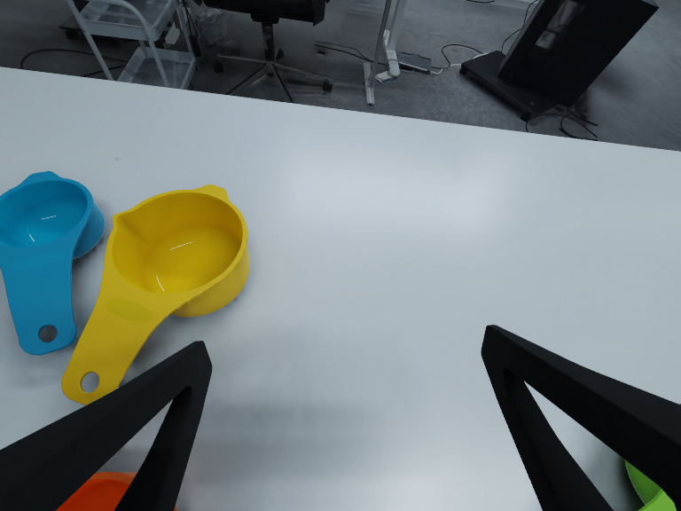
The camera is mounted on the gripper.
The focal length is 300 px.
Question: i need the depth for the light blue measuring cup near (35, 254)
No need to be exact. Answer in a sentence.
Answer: That's 20 cm.

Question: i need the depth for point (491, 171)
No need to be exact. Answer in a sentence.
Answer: That's 35 cm.

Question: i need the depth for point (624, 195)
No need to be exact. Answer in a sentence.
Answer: That's 36 cm.

